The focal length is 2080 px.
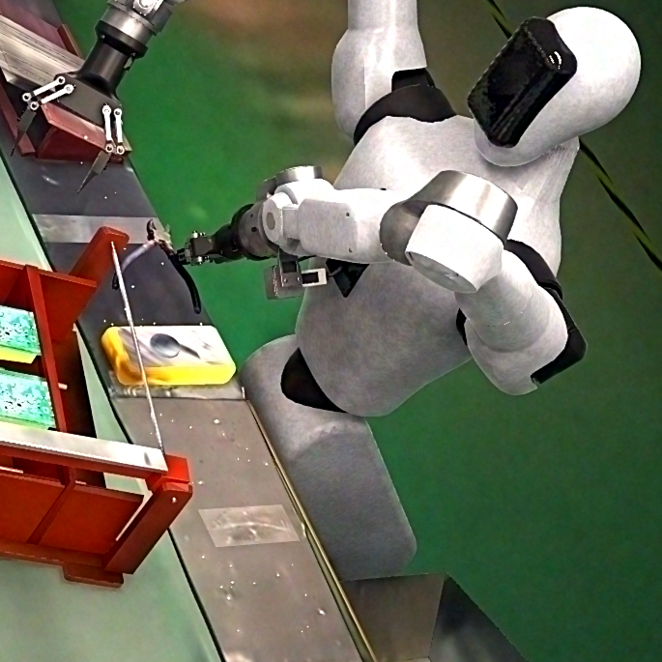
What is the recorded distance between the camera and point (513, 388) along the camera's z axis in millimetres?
2484

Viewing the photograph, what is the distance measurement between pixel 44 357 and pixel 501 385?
1.765ft

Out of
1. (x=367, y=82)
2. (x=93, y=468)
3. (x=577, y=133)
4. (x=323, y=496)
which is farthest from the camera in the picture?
(x=323, y=496)

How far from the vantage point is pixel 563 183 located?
256.6 centimetres

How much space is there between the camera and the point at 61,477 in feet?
7.613

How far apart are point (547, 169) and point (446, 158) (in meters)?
0.127

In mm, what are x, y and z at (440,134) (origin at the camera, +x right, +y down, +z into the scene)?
(136, -245, 2604)

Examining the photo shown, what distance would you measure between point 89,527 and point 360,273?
47.7cm

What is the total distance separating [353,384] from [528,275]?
0.433 metres

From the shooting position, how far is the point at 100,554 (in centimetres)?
243.3

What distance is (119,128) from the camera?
8.149 feet

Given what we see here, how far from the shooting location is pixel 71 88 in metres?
2.469

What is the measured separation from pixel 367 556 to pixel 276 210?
782mm

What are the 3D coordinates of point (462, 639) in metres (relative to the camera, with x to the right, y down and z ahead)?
(0.188, 0.440, 2.981)

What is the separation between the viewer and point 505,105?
2.440 meters

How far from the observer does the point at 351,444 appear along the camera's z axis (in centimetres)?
279.8

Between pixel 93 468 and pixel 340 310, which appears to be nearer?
pixel 93 468

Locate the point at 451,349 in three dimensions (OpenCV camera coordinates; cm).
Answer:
(15.0, 2.3, 258.8)

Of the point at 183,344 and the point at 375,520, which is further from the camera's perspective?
the point at 375,520

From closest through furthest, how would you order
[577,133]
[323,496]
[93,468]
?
[93,468] → [577,133] → [323,496]

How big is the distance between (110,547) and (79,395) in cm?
23.6

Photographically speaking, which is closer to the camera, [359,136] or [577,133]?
[577,133]

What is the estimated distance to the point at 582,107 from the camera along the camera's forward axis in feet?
7.979
